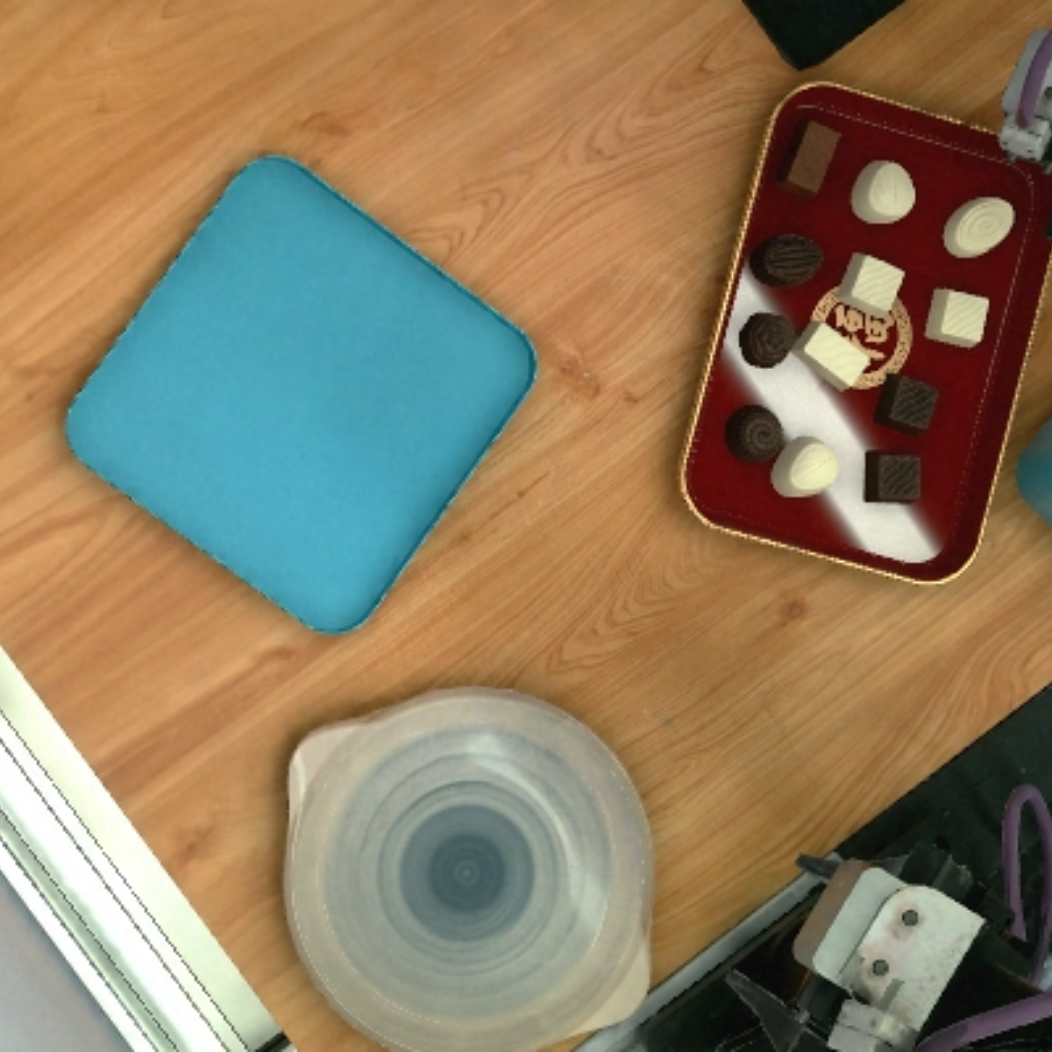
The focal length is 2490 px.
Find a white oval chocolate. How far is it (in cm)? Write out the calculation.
Location: (963, 230)
Opposite edges: (947, 247), (1009, 205)
Span in the image = sqrt((1009 - 947)^2 + (247 - 205)^2) = 75 px
Actual span: about 3.9 cm
Distance from the camera = focal length * actual span / span in the image = 2490 * 3.9 / 75 = 129.5 cm
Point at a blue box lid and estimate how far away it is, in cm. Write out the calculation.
Location: (309, 408)
Opposite edges: (194, 545), (410, 247)
Span in the image = sqrt((410 - 194)^2 + (545 - 247)^2) = 368 px
Actual span: about 18.8 cm
Distance from the camera = focal length * actual span / span in the image = 2490 * 18.8 / 368 = 127.2 cm
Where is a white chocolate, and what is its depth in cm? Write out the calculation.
Location: (792, 472)
Opposite edges: (773, 466), (838, 466)
Span in the image = 838 - 773 = 65 px
Actual span: about 3.3 cm
Distance from the camera = focal length * actual span / span in the image = 2490 * 3.3 / 65 = 126.4 cm
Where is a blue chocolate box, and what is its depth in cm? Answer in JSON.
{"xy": [1042, 495], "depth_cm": 129.5}
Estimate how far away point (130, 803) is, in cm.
125.8
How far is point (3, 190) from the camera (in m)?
1.244
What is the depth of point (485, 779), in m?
1.276
